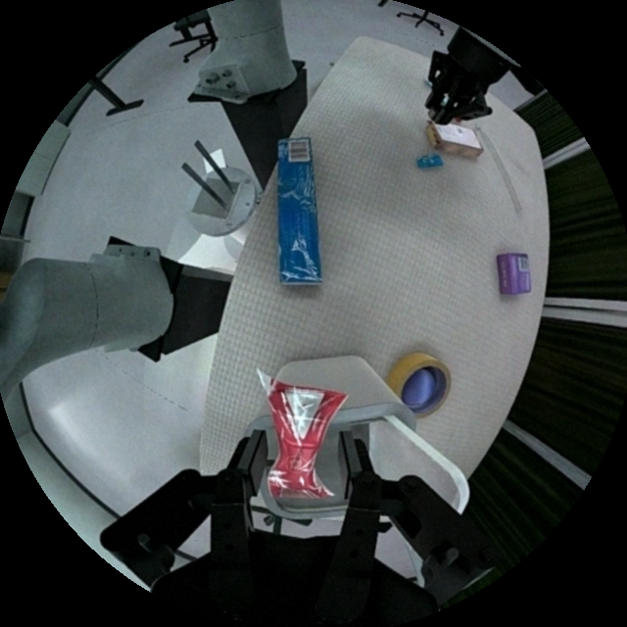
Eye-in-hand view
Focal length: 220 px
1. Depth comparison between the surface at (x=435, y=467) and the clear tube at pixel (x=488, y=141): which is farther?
I think the clear tube at pixel (x=488, y=141).
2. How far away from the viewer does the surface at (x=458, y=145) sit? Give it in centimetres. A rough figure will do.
Close to 26 centimetres.
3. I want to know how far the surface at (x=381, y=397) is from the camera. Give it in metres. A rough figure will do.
I'd estimate 0.16 metres.
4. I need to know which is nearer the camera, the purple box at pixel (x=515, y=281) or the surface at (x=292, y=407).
Should be the surface at (x=292, y=407).
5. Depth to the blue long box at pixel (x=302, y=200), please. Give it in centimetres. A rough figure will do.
It's about 25 centimetres away.
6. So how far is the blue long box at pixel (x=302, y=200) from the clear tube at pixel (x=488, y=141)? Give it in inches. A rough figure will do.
18 inches or so.
